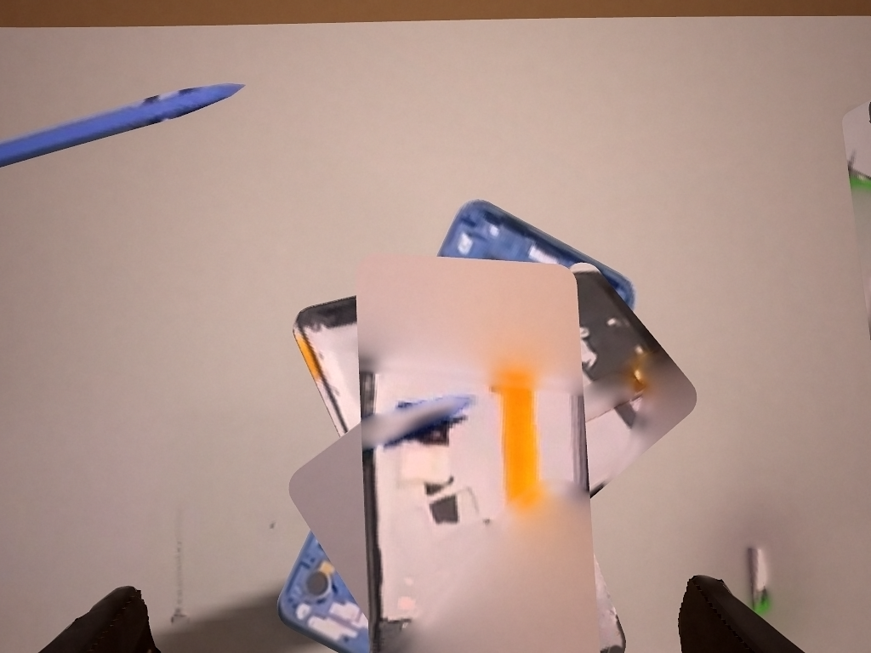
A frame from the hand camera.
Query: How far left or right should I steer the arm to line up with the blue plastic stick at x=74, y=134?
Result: 13.5 cm to the left.
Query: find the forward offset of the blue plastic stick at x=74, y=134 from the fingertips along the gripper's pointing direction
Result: 16.9 cm.
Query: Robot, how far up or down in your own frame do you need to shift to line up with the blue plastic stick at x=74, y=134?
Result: 5.5 cm up.
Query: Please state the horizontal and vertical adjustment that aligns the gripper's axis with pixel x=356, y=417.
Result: 2.4 cm to the left; 4.3 cm down.
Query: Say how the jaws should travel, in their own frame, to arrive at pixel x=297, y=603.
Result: 4.5 cm to the left; 9.4 cm down; 7.1 cm forward.
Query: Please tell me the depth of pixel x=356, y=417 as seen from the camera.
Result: 21.4 cm.
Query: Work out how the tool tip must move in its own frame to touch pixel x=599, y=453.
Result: 6.6 cm to the right; 4.7 cm down; 9.4 cm forward.
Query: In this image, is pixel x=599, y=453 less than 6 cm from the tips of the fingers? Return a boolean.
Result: False
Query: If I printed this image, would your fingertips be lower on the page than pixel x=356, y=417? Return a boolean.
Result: True.
